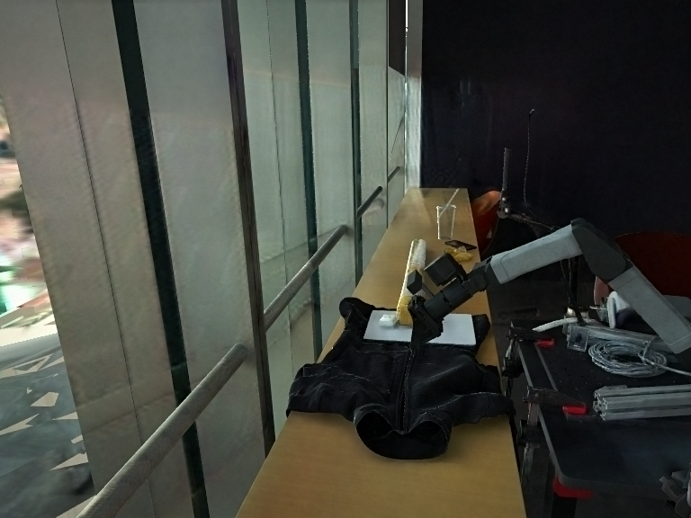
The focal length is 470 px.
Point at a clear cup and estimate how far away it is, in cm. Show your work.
Location: (443, 215)
Edges: (444, 240), (446, 210)
Span in the image = √((446 − 444)² + (240 − 210)²) = 30 px
Physical span ≈ 14.5 cm
Distance = focal length × physical span / span in the image = 470 × 14.5 / 30 = 227.2 cm
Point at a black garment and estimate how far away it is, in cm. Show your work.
Location: (452, 397)
Edges: (300, 368), (502, 394)
Span in the image = √((502 − 300)² + (394 − 368)²) = 204 px
Physical span ≈ 46.8 cm
Distance = focal length × physical span / span in the image = 470 × 46.8 / 204 = 107.8 cm
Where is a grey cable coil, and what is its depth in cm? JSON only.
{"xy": [637, 370], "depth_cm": 99.0}
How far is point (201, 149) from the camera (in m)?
0.831
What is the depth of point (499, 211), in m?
1.335
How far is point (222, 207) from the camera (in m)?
0.856
